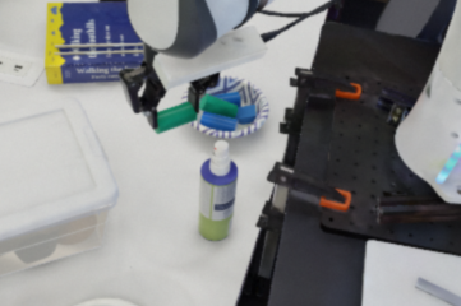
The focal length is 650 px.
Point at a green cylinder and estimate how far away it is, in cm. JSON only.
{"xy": [184, 110], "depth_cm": 90.7}
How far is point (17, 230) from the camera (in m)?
0.790
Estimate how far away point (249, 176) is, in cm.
105.2
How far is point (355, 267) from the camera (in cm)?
78.1
